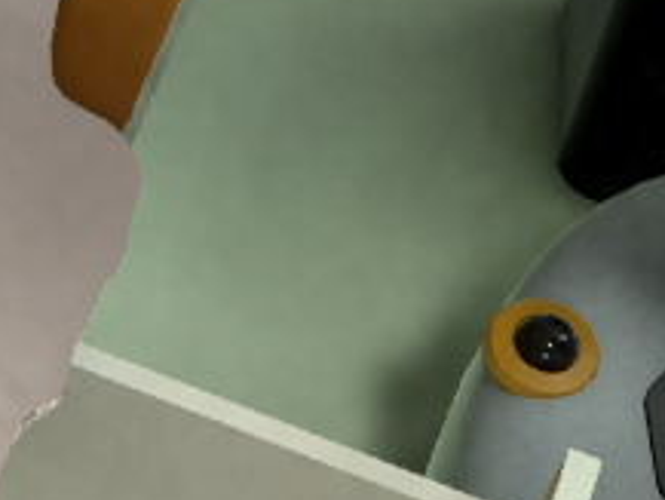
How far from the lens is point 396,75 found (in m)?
3.036

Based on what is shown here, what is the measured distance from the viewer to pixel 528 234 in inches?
117.54

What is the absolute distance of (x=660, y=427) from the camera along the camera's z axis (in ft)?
8.495

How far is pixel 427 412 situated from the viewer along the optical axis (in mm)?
2886

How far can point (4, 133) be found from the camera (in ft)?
7.330

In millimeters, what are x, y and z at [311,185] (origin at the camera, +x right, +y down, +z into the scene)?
(-14, -43, 2966)

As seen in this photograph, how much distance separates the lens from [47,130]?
2.243 m

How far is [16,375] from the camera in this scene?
2157 millimetres

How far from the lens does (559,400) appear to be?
2.591 metres

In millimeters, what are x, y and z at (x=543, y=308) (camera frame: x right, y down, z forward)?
(126, 35, 2620)

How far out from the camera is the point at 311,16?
3.046 meters

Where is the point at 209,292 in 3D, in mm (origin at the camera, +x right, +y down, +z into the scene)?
(-80, 28, 2899)
